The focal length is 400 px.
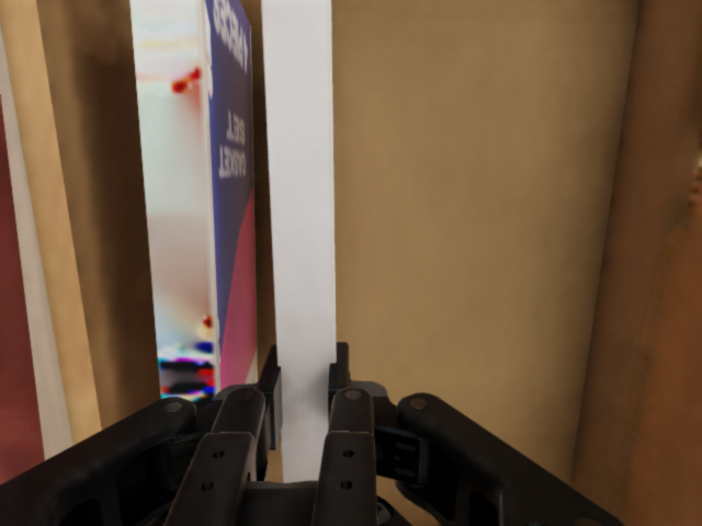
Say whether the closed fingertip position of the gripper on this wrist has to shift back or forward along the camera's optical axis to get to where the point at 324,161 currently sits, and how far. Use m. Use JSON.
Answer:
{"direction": "back", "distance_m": 0.036}

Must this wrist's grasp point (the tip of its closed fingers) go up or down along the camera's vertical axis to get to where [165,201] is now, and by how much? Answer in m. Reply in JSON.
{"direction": "up", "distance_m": 0.062}

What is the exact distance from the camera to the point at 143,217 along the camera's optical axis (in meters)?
0.182

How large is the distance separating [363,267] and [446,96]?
10.8 cm

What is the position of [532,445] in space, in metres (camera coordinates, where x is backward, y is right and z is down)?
(-0.280, 0.127, 0.128)

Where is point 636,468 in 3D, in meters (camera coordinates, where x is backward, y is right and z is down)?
(-0.227, 0.162, 0.117)

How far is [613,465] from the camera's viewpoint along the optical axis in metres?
0.245

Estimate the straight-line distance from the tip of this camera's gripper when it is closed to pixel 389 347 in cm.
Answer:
10.2

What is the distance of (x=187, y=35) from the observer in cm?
12.0

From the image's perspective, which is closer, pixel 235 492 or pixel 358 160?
pixel 235 492

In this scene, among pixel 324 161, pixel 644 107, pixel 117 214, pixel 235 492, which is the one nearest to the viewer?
pixel 235 492

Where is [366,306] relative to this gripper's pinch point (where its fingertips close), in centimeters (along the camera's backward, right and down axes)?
(-8.5, 2.6, -1.5)

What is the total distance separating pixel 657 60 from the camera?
0.209 metres

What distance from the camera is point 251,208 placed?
21.8cm

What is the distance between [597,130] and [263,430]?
0.795 ft

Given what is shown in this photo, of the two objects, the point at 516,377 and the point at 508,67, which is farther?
the point at 516,377

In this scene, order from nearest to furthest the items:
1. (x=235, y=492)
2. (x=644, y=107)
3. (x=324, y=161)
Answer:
(x=235, y=492) → (x=324, y=161) → (x=644, y=107)

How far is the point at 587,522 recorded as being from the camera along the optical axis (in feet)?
0.242

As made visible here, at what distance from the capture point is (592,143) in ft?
0.775

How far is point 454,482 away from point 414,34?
0.213 metres

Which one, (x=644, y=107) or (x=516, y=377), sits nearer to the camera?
(x=644, y=107)

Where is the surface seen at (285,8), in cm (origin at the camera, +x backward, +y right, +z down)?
(-11.8, -1.9, -7.5)

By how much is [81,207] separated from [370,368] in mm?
182

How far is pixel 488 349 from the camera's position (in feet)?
0.856

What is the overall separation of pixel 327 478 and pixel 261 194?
0.577 feet

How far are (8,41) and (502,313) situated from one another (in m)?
0.258

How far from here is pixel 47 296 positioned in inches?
4.89
